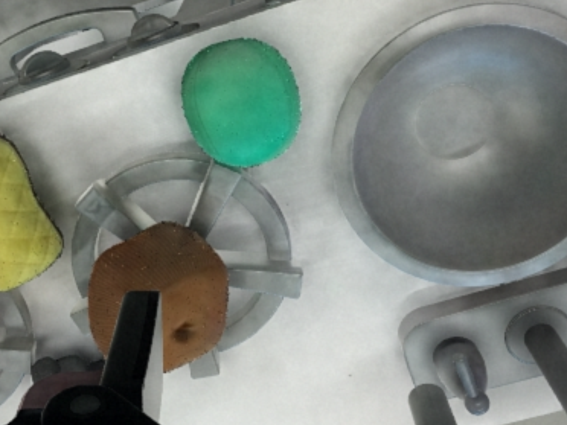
[INFO] gripper-frame in-plane end effector move to the tap knob at [458, 367]: 4 inches to the right; 6 inches down
[INFO] gripper-frame in-plane end effector move to the surface at [381, 410]: 3 inches to the right; 9 inches down
[INFO] the green plushie at [255, 98] approach-axis distance ahead of gripper: 9 inches
[INFO] the green plushie at [255, 98] lateral side relative to the gripper: left
